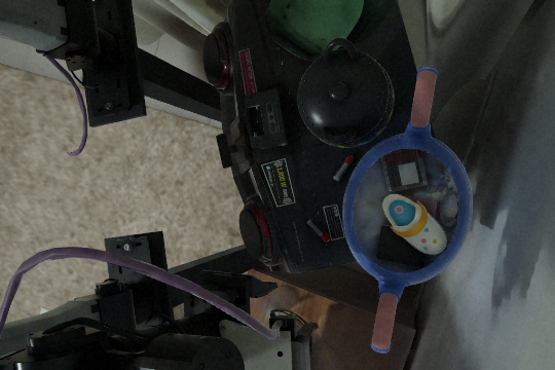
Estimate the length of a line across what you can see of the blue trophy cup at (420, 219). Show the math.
Actual size: about 13.7 cm
Edges: (351, 174), (462, 246)
Size in the image = sqrt((462 - 351)^2 + (246 - 174)^2) = 132 px
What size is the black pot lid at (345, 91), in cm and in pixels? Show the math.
Actual size: about 11.8 cm
Edges: (313, 132), (372, 59)
Size in the image = sqrt((372 - 313)^2 + (132 - 59)^2) = 94 px
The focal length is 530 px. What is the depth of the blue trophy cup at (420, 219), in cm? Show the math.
Depth = focal length * actual size / size in the image = 530 * 13.7 / 132 = 55.0 cm
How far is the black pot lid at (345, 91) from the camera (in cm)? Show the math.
Depth = focal length * actual size / size in the image = 530 * 11.8 / 94 = 66.5 cm
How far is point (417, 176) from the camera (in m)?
0.591
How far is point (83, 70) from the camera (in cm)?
86.9
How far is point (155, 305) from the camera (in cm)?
81.7
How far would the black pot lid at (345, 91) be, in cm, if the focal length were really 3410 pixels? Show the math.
Depth = focal length * actual size / size in the image = 3410 * 11.8 / 94 = 428.1 cm
